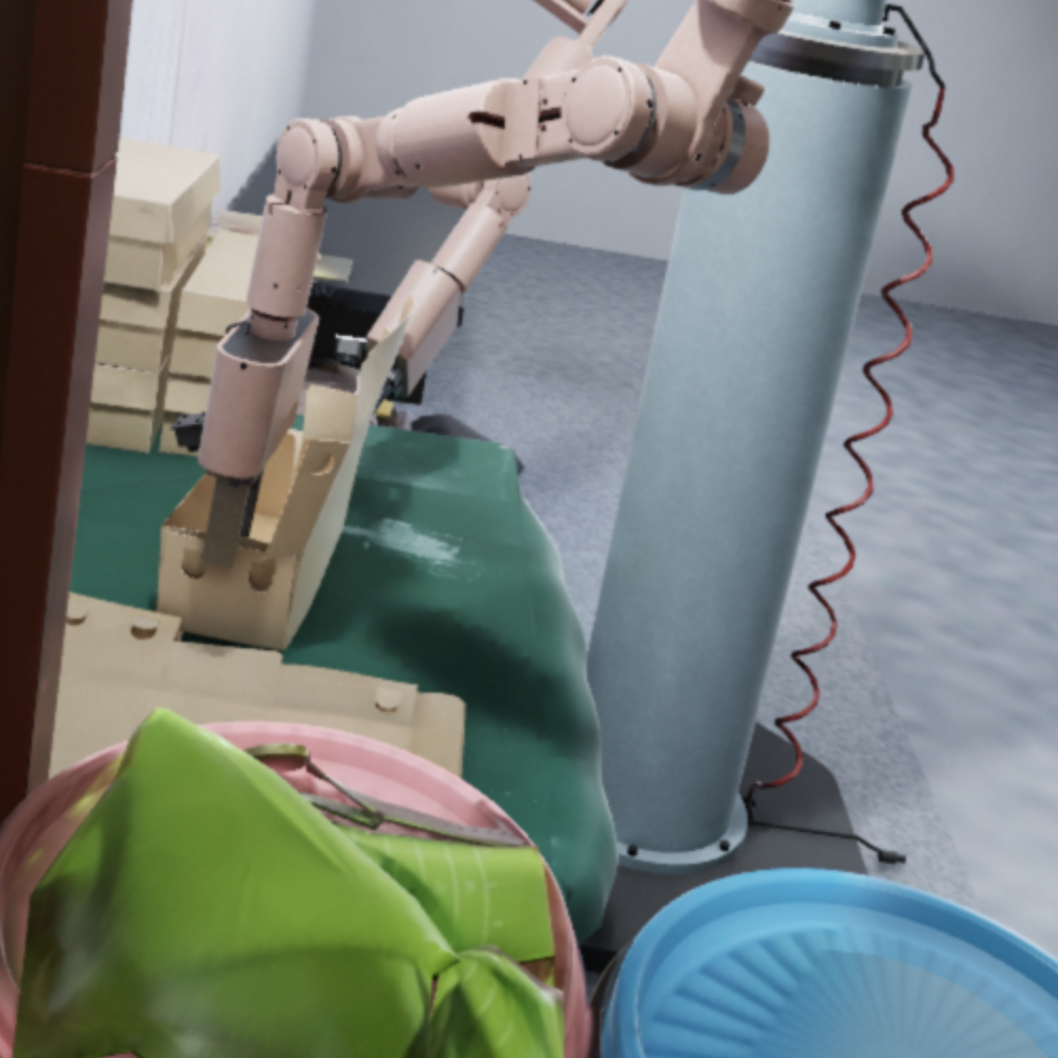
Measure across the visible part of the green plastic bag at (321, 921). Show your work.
Physical size ≈ 23.8 cm
Edges: (38, 883), (555, 953)
Apparent size = √((555 - 38)² + (953 - 883)²) = 522 px
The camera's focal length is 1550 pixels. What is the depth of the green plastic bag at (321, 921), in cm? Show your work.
Distance from the camera = focal length · physical size / apparent size = 1550 · 23.8 / 522 = 70.7 cm
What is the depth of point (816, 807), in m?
1.641
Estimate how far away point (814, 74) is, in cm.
129.3
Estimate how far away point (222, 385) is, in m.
1.142
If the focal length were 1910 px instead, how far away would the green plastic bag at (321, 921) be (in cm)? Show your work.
Distance from the camera = focal length · physical size / apparent size = 1910 · 23.8 / 522 = 87.1 cm
